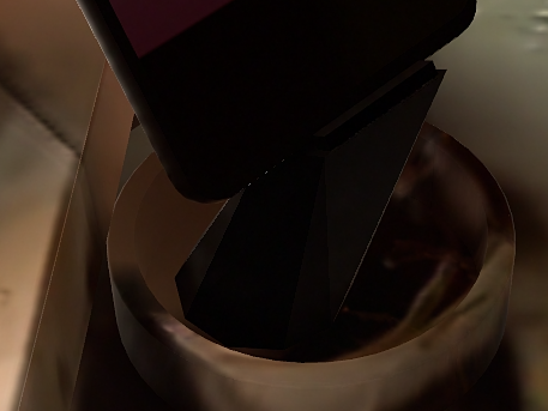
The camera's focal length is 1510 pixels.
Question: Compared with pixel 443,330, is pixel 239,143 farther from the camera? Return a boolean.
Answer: False

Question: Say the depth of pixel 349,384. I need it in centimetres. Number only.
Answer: 29.8

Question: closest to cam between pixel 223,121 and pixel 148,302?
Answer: pixel 223,121

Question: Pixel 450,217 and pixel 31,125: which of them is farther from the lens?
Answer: pixel 450,217

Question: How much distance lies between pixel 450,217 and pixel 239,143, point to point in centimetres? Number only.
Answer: 10.7

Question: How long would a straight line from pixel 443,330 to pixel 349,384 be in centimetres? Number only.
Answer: 2.3

